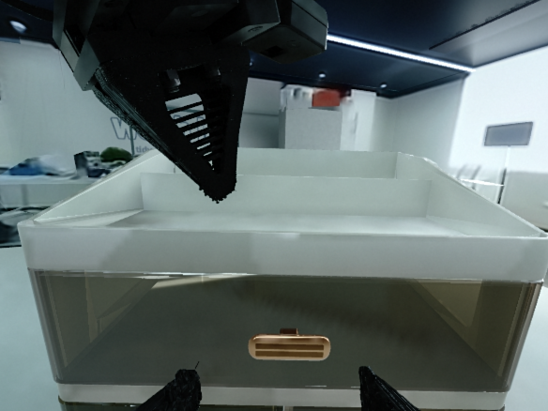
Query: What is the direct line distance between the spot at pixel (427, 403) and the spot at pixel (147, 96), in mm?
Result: 184
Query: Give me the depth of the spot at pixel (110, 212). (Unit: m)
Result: 0.150
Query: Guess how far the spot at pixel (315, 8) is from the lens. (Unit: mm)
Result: 136
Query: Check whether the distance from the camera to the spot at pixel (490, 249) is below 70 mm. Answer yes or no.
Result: No
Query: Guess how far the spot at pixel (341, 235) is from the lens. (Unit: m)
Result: 0.092
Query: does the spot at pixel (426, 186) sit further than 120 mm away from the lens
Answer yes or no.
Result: Yes
